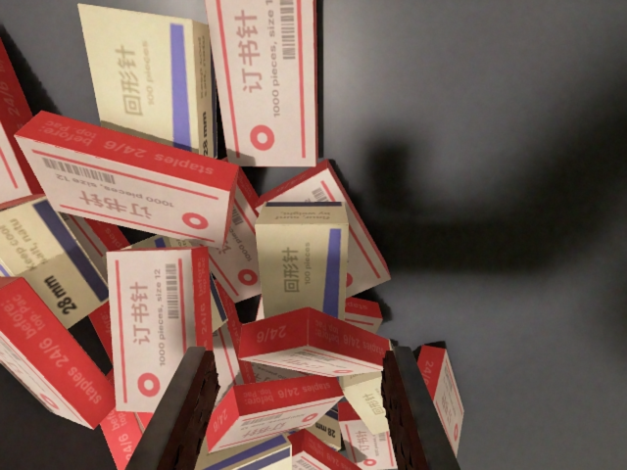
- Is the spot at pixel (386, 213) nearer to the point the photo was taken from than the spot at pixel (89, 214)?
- no
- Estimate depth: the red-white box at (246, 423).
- 153mm
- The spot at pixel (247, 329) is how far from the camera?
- 138mm
